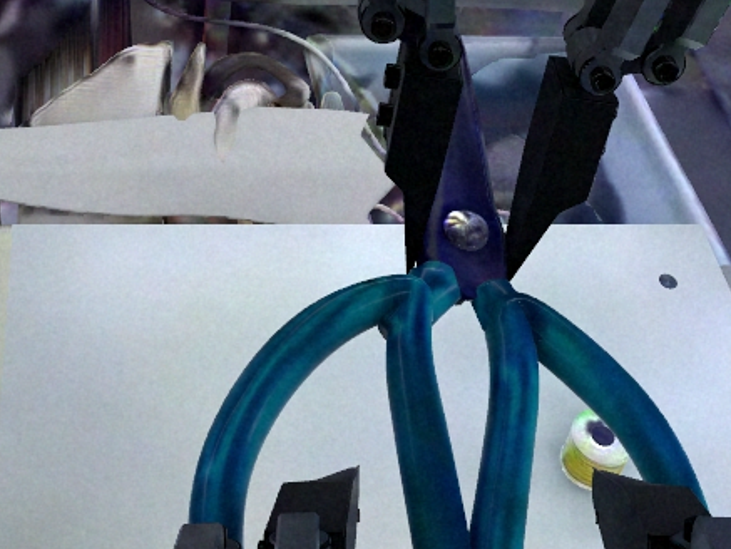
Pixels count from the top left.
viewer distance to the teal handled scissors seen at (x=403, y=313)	24.7 cm
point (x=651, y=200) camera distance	118.4 cm
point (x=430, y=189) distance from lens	24.6 cm
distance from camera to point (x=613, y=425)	24.5 cm
